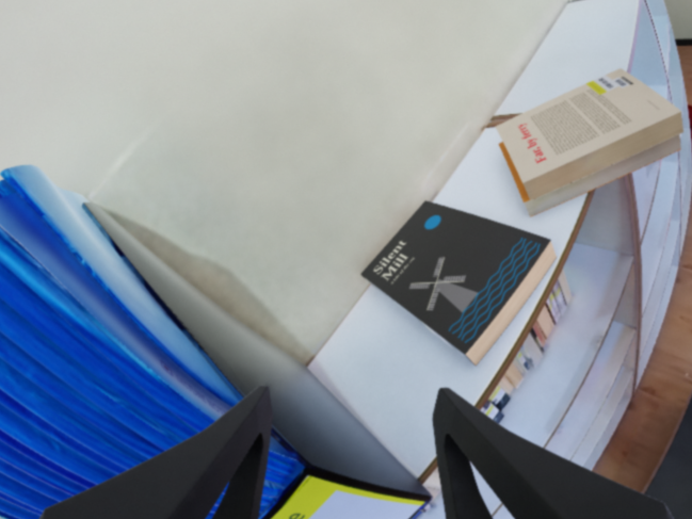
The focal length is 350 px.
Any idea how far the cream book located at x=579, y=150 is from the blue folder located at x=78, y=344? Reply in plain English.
Straight-line distance, the cream book located at x=579, y=150 to the blue folder located at x=78, y=344: 41.6 cm.
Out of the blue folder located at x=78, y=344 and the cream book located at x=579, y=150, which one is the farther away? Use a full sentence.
Between the blue folder located at x=78, y=344 and the cream book located at x=579, y=150, the object deeper in the scene is the cream book.
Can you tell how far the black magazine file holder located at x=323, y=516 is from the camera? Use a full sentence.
From the lens, the black magazine file holder located at x=323, y=516 is about 17.3 cm away.
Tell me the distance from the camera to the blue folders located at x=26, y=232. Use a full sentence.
The distance from the camera to the blue folders located at x=26, y=232 is 9.0 cm.
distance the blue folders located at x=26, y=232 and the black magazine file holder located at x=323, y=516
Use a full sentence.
The segment joining the blue folders located at x=26, y=232 and the black magazine file holder located at x=323, y=516 has a length of 21.5 cm.
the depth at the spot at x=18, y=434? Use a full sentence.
The estimated depth of the spot at x=18, y=434 from the camera is 8.1 cm.
